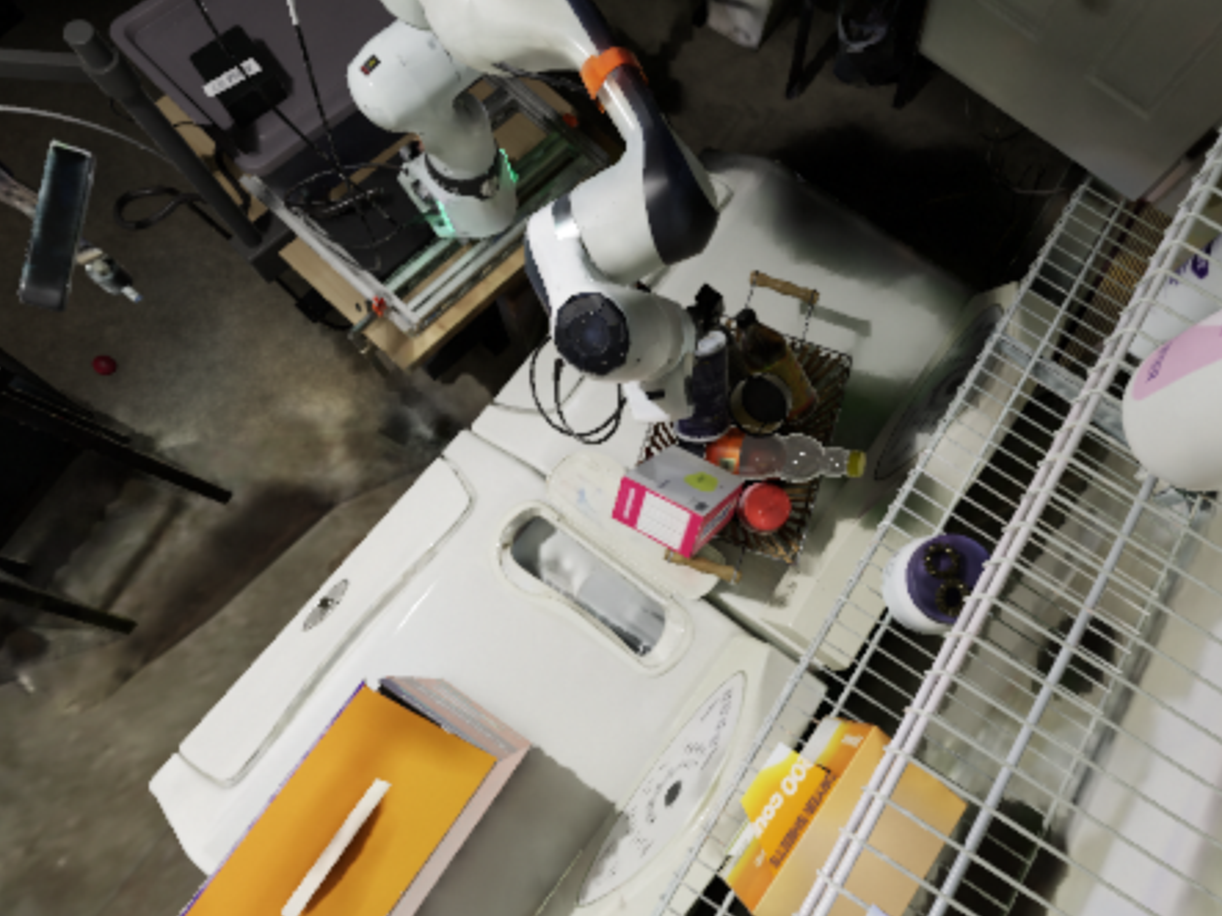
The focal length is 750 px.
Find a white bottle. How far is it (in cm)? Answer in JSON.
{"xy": [1190, 401], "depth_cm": 39.6}
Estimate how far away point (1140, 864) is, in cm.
67.0
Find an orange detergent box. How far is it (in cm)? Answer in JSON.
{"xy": [326, 881], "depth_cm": 72.3}
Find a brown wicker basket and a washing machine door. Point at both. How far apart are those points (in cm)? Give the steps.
Brown wicker basket: pixel (809, 299), depth ~ 108.5 cm
Washing machine door: pixel (277, 685), depth ~ 106.9 cm
Gap in the image plane ~ 94.4 cm
Depth gap = 108.5 - 106.9 = 1.6 cm
Straight-line distance = sqrt(gap in the image plane**2 + depth gap**2) = sqrt(94.4**2 + 1.6**2) = 94.4 cm
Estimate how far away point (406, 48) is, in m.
0.984
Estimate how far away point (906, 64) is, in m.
2.272
